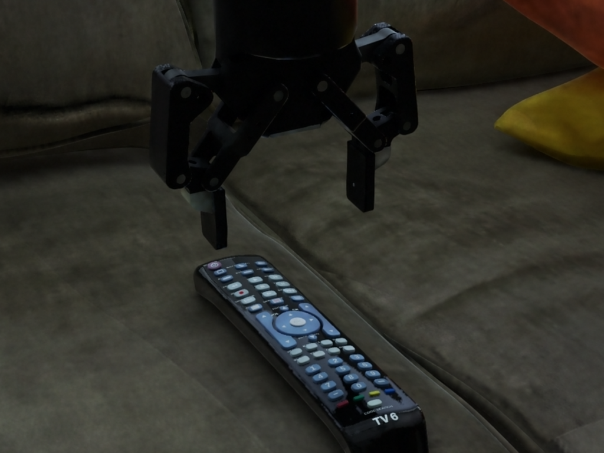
Taking depth into account, the black remote at column 299, row 347 and the surface at column 249, row 382 are 34 mm apart.
Taking depth into account, the surface at column 469, row 76 and the surface at column 1, row 433 are 617 mm apart.
Taking depth into account, the surface at column 452, row 345 and the surface at column 410, row 308 are 52 mm apart.
Taking depth into account, the surface at column 49, row 371 and the surface at column 330, row 164 are 333 mm apart.
